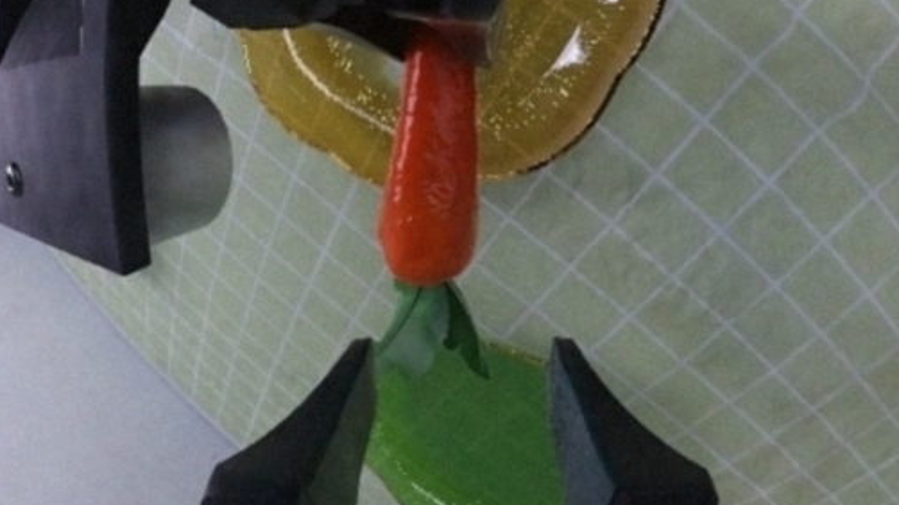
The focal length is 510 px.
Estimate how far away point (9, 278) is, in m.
0.56
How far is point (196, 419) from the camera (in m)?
0.62
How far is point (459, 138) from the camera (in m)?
0.17
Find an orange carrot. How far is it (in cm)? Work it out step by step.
Pixel: (439, 203)
Opposite edges: (381, 203), (479, 198)
Apparent size = √((479 − 381)² + (203 − 198)²) = 98 px
True size ≈ 3.5 cm
Distance = focal length × true size / apparent size = 510 × 3.5 / 98 = 18.2 cm
